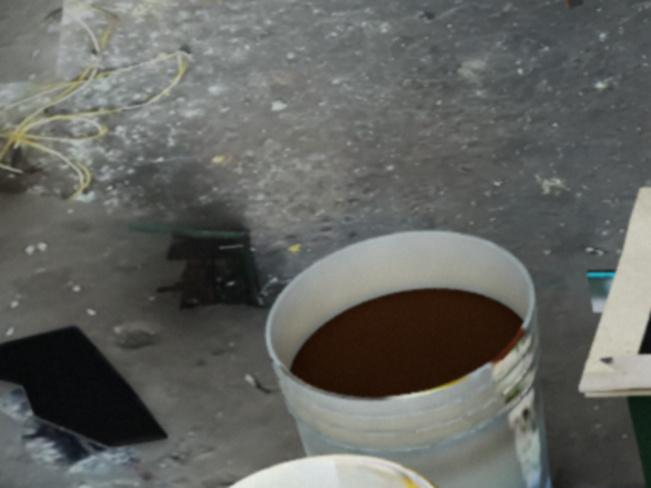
> How far is it from the black sheet at column 83, row 374 over to the surface at column 79, row 399?
0.05 m
> How far from the surface at column 365, row 340 is the surface at column 322, row 314?
0.07 m
> From the camera, how far is the surface at column 425, row 465?
4.00 m
> Is the surface at column 471, row 476 more distant from the camera than 2 m? Write 1 for yes and 0 for no.
1
> Distance of the surface at column 414, row 354 from the lens?
4.11 m
> Roughly how much farther back than the surface at column 520, row 357 is the black sheet at column 83, row 374?
0.66 m
> depth from camera for the surface at column 365, row 340
4.15 m
> Tell me the distance from the viewpoint to the surface at column 322, row 314.
4.18 m
